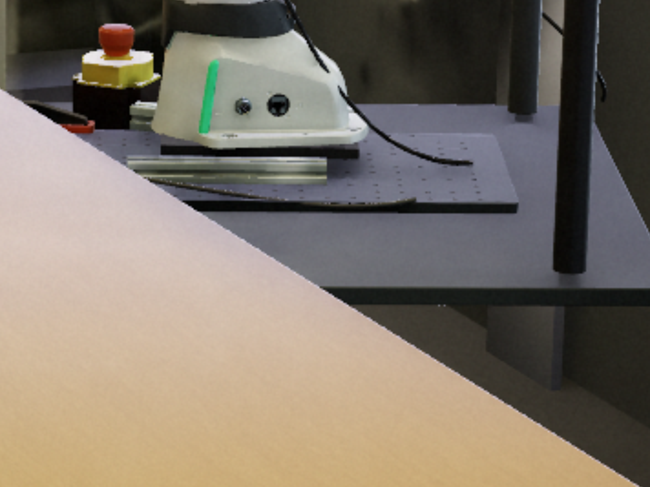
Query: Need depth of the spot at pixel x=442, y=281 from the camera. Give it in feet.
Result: The camera is 12.5 ft from the spot at pixel x=442, y=281.
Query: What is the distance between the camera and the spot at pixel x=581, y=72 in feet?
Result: Around 12.3 ft.
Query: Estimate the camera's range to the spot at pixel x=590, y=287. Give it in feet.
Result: About 12.5 ft.
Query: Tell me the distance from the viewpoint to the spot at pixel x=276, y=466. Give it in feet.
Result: Depth: 9.9 ft.
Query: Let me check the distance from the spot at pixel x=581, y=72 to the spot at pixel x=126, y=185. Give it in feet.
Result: Straight line: 1.4 ft.
